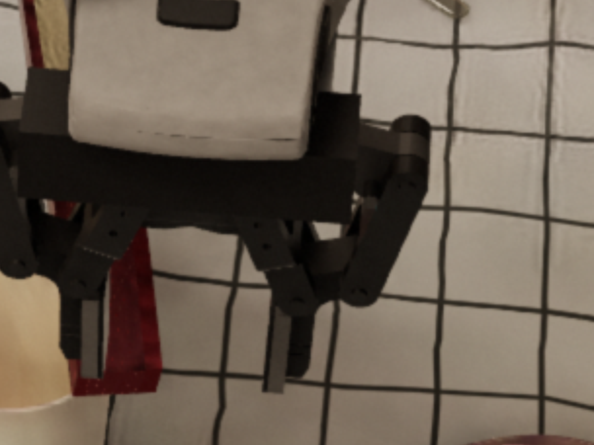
What's the depth of pixel column 159, row 235 in this frame?
(a) 82 cm
(b) 163 cm
(c) 20 cm
(d) 41 cm
b
How far from the camera would you say pixel column 585, row 241 is?
(a) 165 cm
(b) 94 cm
a
What distance is pixel column 417, row 442 from the camera at?
(a) 86 cm
(b) 157 cm
b
Depth-wise, how much farther is pixel column 458, row 223 than pixel column 106, row 137?
(a) 49 cm
(b) 31 cm
a
Pixel column 294, row 268 — depth?
(a) 129 cm
(b) 311 cm
(c) 201 cm
a
What's the spatial distance between pixel column 585, row 241 and pixel column 458, row 223?
(a) 5 cm
(b) 2 cm
a
Give me the range from the camera to pixel column 567, row 270.
(a) 163 cm
(b) 105 cm
(c) 68 cm
(d) 44 cm
a
What distance separates pixel column 294, row 268 from pixel column 106, row 137?
(a) 15 cm
(b) 10 cm
a
